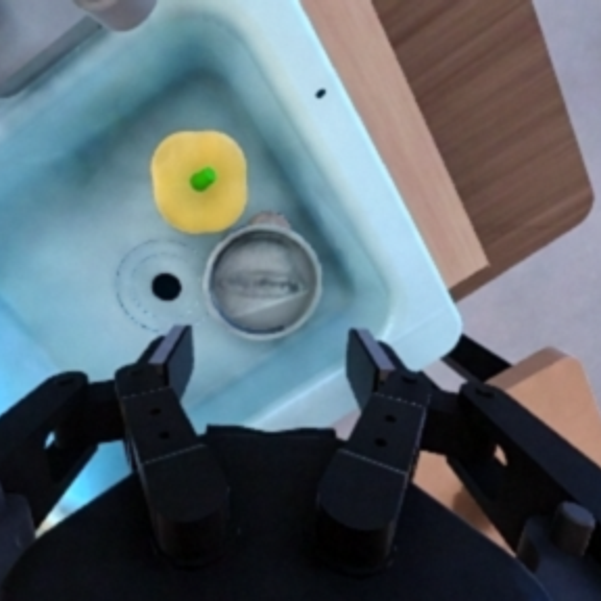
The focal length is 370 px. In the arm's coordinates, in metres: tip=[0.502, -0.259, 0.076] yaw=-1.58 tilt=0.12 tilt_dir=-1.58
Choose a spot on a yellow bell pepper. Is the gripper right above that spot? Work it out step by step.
Yellow bell pepper: pixel (199, 188)
Going straight down, the gripper lands at: (256, 304)
Offset right in the image ≈ -0.028 m
Offset up in the image ≈ 0.064 m
Image right, in the arm's axes = (cos(yaw), sin(yaw)) = (cos(-1.58), sin(-1.58)) = (-0.009, -1.000)
Image up, in the arm's axes = (-sin(yaw), cos(yaw)) = (1.000, -0.009)
Move = offset right * image right + offset up * image up = -0.028 * (-0.009, -1.000) + 0.064 * (1.000, -0.009) = (0.064, 0.027) m
New position = tip + move = (0.502, -0.259) + (0.064, 0.027) = (0.566, -0.232) m
Distance to move = sqrt(0.064^2 + 0.027^2) = 0.069 m
Lined up (within 0.02 m)? 0.069 >= 0.02, so no
